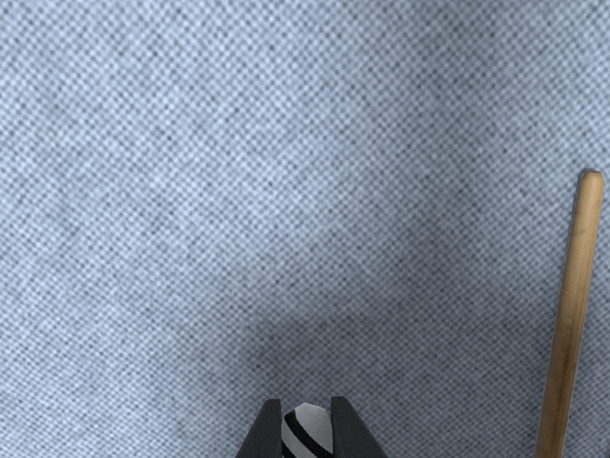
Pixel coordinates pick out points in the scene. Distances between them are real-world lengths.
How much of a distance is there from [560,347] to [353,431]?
58 millimetres

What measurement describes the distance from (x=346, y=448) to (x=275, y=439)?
13mm

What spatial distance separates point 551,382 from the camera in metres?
0.117

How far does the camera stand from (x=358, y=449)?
0.080 meters

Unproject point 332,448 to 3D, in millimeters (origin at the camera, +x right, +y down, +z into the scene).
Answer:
(6, 47, 103)

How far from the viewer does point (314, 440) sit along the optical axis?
0.329 ft

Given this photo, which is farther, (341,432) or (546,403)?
(546,403)

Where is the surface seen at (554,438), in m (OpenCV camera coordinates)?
(0.062, 0.052, 0.120)

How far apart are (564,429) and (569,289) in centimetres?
3.8

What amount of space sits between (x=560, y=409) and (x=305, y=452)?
64 millimetres

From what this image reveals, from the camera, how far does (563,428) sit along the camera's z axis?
4.70 inches

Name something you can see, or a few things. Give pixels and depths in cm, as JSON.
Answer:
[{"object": "tan wooden chopstick", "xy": [584, 215], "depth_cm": 10.3}]

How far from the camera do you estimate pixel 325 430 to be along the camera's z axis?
0.101 meters

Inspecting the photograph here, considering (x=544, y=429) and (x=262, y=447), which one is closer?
(x=262, y=447)

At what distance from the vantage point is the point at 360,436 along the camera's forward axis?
85 mm

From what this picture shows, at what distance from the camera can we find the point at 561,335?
112mm

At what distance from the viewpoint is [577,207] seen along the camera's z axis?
0.104 m
